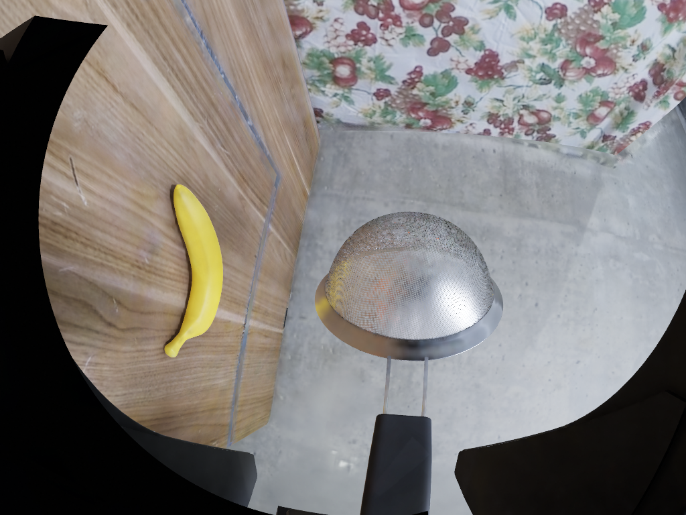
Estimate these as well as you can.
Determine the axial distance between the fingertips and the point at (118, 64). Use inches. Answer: 4.3 inches
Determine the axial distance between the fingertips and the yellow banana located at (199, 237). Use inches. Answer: 8.5 inches
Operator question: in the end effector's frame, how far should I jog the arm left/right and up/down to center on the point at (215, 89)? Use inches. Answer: left 6.0 inches, up 9.5 inches
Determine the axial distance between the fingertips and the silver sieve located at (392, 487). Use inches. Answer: 1.0 inches
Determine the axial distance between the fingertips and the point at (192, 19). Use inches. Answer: 7.4 inches
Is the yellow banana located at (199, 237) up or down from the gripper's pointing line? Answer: up
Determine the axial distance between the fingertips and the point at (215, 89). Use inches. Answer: 10.2 inches
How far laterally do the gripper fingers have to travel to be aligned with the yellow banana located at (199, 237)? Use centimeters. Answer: left 14.8 centimeters
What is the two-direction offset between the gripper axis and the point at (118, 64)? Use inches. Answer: left 7.0 inches, up 8.3 inches
